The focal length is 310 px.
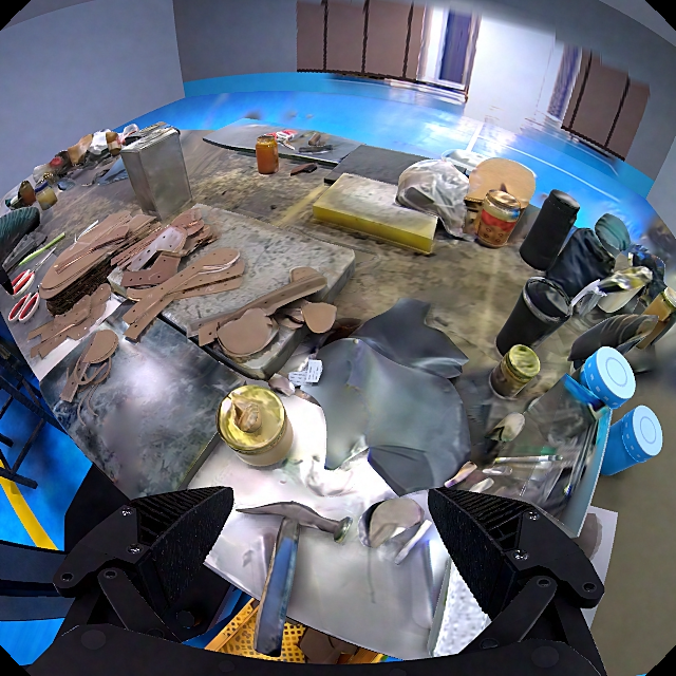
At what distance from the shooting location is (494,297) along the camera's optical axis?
1.964 feet

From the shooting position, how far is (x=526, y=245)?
65.9 centimetres

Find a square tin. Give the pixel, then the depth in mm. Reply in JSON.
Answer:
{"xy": [147, 166], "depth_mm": 603}

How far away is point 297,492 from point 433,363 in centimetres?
26.8

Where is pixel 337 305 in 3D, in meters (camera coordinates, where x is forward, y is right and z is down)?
(0.566, -0.001, -0.058)

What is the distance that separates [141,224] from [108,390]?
44.5 centimetres

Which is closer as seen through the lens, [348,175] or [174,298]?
[174,298]

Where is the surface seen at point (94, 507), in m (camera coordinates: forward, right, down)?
(0.656, -0.741, 0.516)

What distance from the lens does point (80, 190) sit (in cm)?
94.4

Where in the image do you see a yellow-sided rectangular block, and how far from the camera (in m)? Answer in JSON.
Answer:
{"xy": [374, 208], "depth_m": 0.695}

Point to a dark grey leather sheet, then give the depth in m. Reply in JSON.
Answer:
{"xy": [400, 377], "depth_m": 0.441}

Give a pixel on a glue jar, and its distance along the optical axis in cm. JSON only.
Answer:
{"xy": [261, 459], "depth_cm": 35.8}

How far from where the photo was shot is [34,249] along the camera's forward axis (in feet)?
2.228

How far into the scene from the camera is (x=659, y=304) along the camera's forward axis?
446mm

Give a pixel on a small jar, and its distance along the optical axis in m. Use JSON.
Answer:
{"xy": [518, 360], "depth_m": 0.418}

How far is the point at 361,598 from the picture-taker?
0.285m

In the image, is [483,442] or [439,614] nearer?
[439,614]

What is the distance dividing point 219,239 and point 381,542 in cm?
61.9

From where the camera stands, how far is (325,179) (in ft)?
2.712

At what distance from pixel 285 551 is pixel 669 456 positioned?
0.772 metres

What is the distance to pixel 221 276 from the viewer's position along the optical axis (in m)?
0.535

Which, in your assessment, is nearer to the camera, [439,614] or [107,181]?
[439,614]
